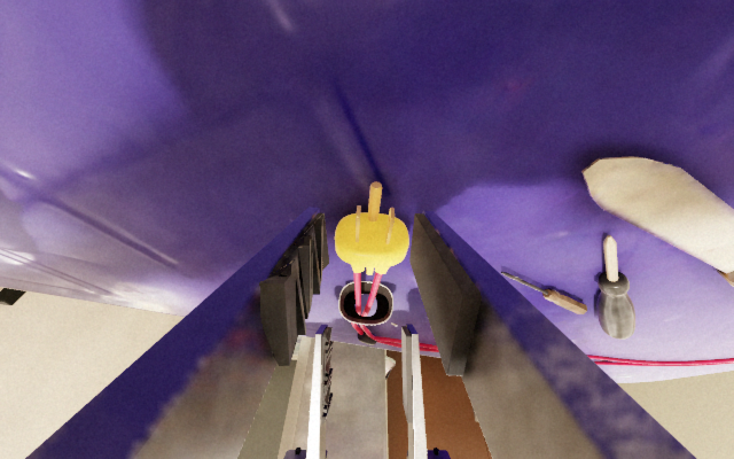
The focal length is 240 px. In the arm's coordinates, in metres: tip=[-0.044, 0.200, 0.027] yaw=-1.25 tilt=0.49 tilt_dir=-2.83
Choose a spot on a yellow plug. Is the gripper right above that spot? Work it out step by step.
Yellow plug: pixel (361, 243)
Going straight down, the gripper lands at: (370, 203)
Gap right in the picture ≈ -0.003 m
Gap up in the picture ≈ -0.012 m
Picture right, in the arm's axes = (cos(yaw), sin(yaw)) = (cos(-1.25), sin(-1.25)) = (0.315, -0.949)
Picture up, in the arm's axes = (-sin(yaw), cos(yaw)) = (0.949, 0.315)
Move = gap right × picture right + gap up × picture up = -0.003 × (0.315, -0.949) + (-0.012) × (0.949, 0.315) = (-0.012, -0.001) m
New position = tip + move = (-0.044, 0.200) + (-0.012, -0.001) = (-0.056, 0.199) m
Length of the move = √((-0.012)² + (-0.001)²) = 0.012 m
Lined up (within 0.02 m)? 0.012 < 0.02, so yes
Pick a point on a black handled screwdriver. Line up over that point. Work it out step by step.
Black handled screwdriver: pixel (618, 316)
Going straight down, the gripper lands at: (370, 203)
Gap right in the picture ≈ 0.163 m
Gap up in the picture ≈ -0.083 m
Picture right, in the arm's axes = (cos(yaw), sin(yaw)) = (cos(-1.25), sin(-1.25)) = (0.315, -0.949)
Picture up, in the arm's axes = (-sin(yaw), cos(yaw)) = (0.949, 0.315)
Move = gap right × picture right + gap up × picture up = 0.163 × (0.315, -0.949) + (-0.083) × (0.949, 0.315) = (-0.027, -0.181) m
New position = tip + move = (-0.044, 0.200) + (-0.027, -0.181) = (-0.071, 0.019) m
Length of the move = √((-0.027)² + (-0.181)²) = 0.183 m
Lined up already (within 0.02 m)? 0.183 ≥ 0.02, so no
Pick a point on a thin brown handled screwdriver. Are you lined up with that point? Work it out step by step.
Thin brown handled screwdriver: pixel (576, 304)
Going straight down, the gripper lands at: (370, 203)
Gap right in the picture ≈ 0.142 m
Gap up in the picture ≈ -0.086 m
Picture right, in the arm's axes = (cos(yaw), sin(yaw)) = (cos(-1.25), sin(-1.25)) = (0.315, -0.949)
Picture up, in the arm's axes = (-sin(yaw), cos(yaw)) = (0.949, 0.315)
Move = gap right × picture right + gap up × picture up = 0.142 × (0.315, -0.949) + (-0.086) × (0.949, 0.315) = (-0.037, -0.162) m
New position = tip + move = (-0.044, 0.200) + (-0.037, -0.162) = (-0.081, 0.038) m
Length of the move = √((-0.037)² + (-0.162)²) = 0.166 m
Lined up (within 0.02 m)? 0.166 ≥ 0.02, so no
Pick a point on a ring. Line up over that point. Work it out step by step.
Ring: pixel (383, 308)
Going straight down, the gripper lands at: (370, 203)
Gap right in the picture ≈ 0.012 m
Gap up in the picture ≈ -0.093 m
Picture right, in the arm's axes = (cos(yaw), sin(yaw)) = (cos(-1.25), sin(-1.25)) = (0.315, -0.949)
Picture up, in the arm's axes = (-sin(yaw), cos(yaw)) = (0.949, 0.315)
Move = gap right × picture right + gap up × picture up = 0.012 × (0.315, -0.949) + (-0.093) × (0.949, 0.315) = (-0.084, -0.041) m
New position = tip + move = (-0.044, 0.200) + (-0.084, -0.041) = (-0.128, 0.159) m
Length of the move = √((-0.084)² + (-0.041)²) = 0.093 m
Lined up already (within 0.02 m)? 0.093 ≥ 0.02, so no
